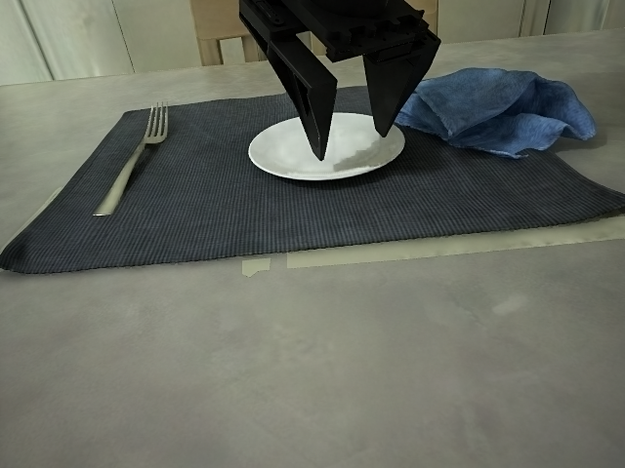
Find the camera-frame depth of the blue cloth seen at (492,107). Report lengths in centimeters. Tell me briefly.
37.2 centimeters.
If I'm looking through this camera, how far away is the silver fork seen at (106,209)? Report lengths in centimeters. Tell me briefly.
It's about 34.9 centimeters away.
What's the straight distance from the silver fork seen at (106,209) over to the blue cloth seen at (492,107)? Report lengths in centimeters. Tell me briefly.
33.0 centimeters or so.
